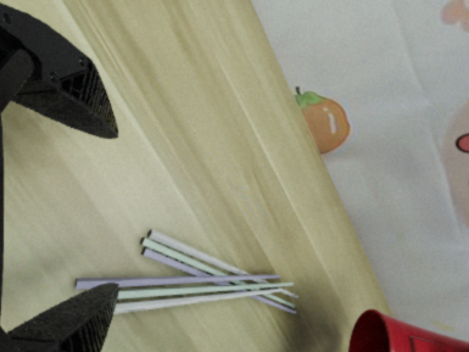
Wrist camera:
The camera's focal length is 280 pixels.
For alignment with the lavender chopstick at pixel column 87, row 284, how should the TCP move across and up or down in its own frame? Left: 5.0 cm / down: 6.5 cm
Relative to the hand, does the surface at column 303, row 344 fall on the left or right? Right
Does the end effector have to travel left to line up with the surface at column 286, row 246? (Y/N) N
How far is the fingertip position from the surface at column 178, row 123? About 14.5 cm
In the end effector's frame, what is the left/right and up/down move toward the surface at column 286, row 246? Right: 13.5 cm / down: 5.6 cm
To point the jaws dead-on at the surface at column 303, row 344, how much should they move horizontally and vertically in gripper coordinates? Right: 15.9 cm / down: 19.3 cm
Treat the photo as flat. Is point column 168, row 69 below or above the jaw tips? Above
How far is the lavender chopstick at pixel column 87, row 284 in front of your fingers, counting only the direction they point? About 3.2 cm
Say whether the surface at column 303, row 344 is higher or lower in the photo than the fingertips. Lower
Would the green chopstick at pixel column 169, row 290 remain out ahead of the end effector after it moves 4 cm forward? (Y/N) Y
